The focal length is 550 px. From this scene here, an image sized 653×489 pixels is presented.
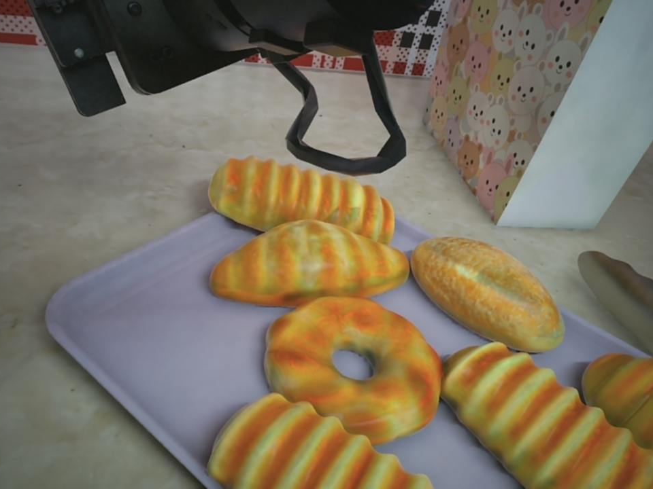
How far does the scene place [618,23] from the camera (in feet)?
1.339

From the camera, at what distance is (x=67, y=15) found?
220 millimetres

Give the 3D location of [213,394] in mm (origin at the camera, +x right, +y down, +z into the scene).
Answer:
(-63, 84, 306)

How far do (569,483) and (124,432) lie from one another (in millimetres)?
225

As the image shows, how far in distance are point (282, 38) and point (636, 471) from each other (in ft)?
0.855

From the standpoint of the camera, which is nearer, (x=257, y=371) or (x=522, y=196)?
(x=257, y=371)

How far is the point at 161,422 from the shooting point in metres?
0.285

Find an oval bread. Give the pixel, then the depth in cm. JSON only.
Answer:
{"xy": [496, 302], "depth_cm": 36.4}

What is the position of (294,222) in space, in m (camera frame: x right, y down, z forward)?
(-0.023, -0.015, 0.385)

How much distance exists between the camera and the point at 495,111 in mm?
509

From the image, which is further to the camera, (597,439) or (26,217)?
(26,217)

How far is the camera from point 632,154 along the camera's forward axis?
486mm

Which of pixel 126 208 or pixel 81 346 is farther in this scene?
pixel 126 208

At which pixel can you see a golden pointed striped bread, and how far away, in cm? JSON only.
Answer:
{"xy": [285, 256], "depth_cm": 35.7}

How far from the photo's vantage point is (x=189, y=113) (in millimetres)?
571

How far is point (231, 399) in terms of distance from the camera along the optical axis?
30.6 cm

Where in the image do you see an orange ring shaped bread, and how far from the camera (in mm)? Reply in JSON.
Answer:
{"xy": [335, 328], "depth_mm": 337}

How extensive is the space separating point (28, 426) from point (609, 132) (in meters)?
0.468

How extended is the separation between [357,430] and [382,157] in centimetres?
16.8

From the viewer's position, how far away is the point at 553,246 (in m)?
0.501
